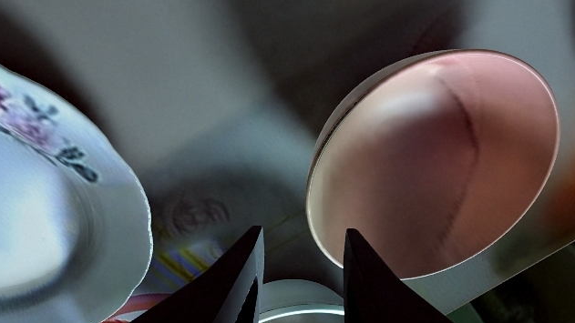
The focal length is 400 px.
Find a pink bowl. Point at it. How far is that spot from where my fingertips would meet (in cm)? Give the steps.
Where the fingertips would meet: pixel (304, 242), depth ≈ 12.0 cm
Pink bowl: pixel (491, 122), depth ≈ 18.7 cm
Ahead = object depth − fingertip depth = 18.7 − 12.0 = 6.7 cm
Right of the fingertips ≈ 8.8 cm
Down from the fingertips ≈ -5.0 cm
Total distance = √(ahead² + right² + down²) = √(6.7² + 8.8² + (-5.0)²) = 12.1 cm
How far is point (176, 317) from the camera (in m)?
0.067
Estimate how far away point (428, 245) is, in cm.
20.7
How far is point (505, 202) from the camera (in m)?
0.194
